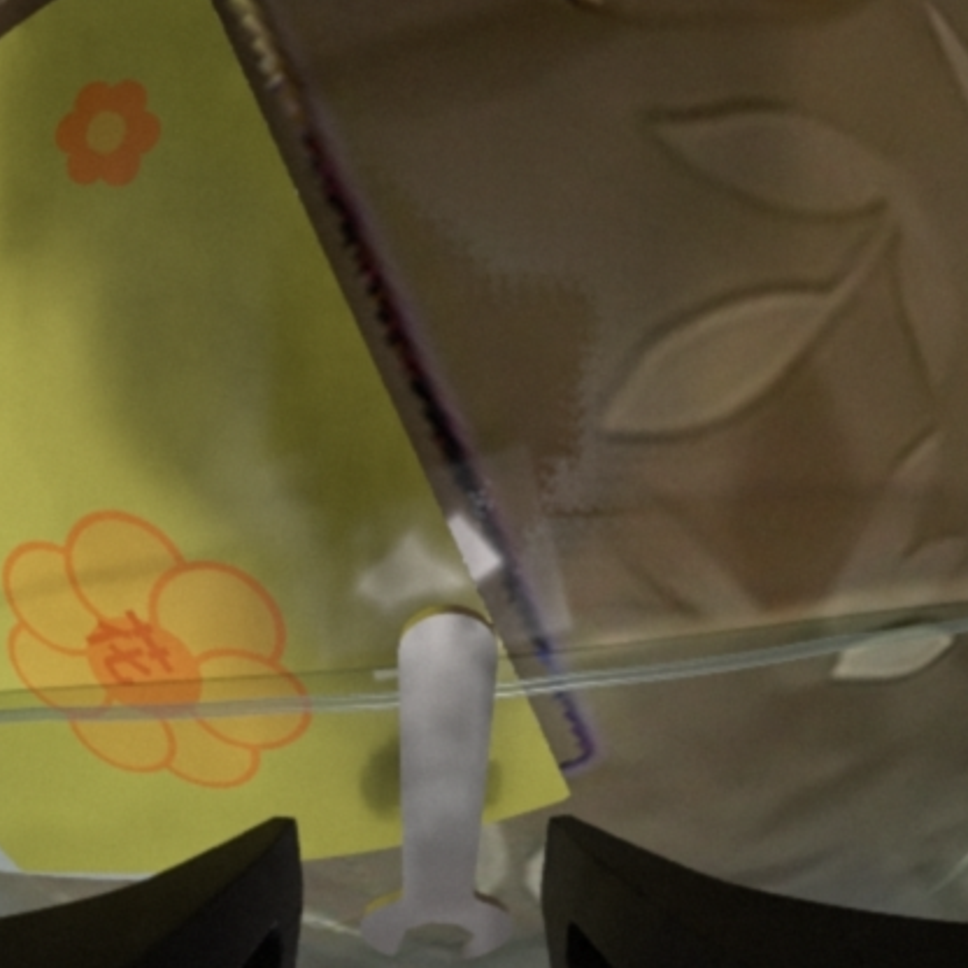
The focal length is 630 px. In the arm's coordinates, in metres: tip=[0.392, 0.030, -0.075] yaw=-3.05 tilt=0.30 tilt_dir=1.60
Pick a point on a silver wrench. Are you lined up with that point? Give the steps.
Silver wrench: at (438, 855)
Where the gripper would land: (423, 826)
Error right in the image ~ 0.002 m
Error up in the image ~ -0.007 m
Image right, in the arm's axes = (cos(yaw), sin(yaw)) = (cos(-3.05), sin(-3.05)) = (-0.996, -0.091)
Image up, in the arm's axes = (-sin(yaw), cos(yaw)) = (0.091, -0.996)
Move = error right * image right + error up * image up = 0.002 * (-0.996, -0.091) + (-0.007) * (0.091, -0.996) = (-0.003, 0.007) m
Goal = tip + move = (0.392, 0.030) + (-0.003, 0.007) = (0.389, 0.037) m
Distance to move = sqrt((-0.003)**2 + 0.007**2) = 0.008 m
Lined up (within 0.02 m)? 0.008 < 0.02, so yes
